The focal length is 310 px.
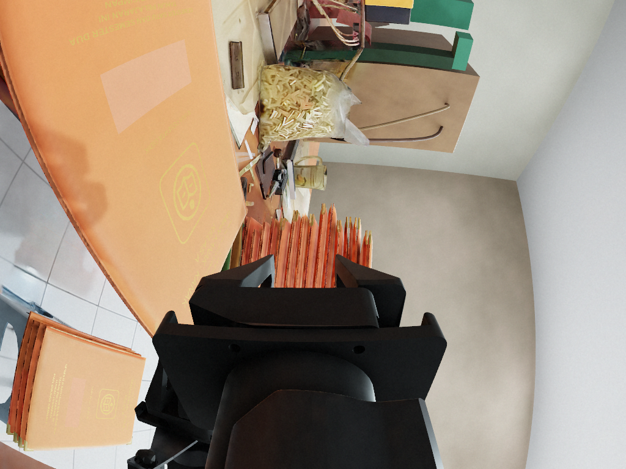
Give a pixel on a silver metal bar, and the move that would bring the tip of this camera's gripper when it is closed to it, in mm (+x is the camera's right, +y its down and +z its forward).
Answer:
(268, 33), offset (-79, -400, 303)

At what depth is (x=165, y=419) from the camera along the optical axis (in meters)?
0.244

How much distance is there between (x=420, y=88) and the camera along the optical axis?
760 millimetres

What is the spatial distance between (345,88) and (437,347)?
534 mm

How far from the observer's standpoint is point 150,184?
0.201m

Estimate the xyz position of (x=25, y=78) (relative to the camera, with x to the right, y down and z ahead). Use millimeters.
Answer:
(-131, -72, 86)

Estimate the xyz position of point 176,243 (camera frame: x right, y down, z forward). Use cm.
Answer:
(-11.5, 0.7, 24.6)

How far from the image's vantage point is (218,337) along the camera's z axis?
93 millimetres

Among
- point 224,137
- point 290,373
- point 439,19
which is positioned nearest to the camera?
point 290,373

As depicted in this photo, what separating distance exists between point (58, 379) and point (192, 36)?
1.940ft

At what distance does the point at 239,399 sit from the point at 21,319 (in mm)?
680

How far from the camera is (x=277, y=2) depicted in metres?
0.535

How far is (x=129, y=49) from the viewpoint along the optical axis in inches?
5.97

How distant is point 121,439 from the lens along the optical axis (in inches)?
21.16

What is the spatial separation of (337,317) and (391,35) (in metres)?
1.167

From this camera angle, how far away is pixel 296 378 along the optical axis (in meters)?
0.084

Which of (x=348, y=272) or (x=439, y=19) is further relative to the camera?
(x=439, y=19)

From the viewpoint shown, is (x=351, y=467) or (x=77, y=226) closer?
(x=351, y=467)
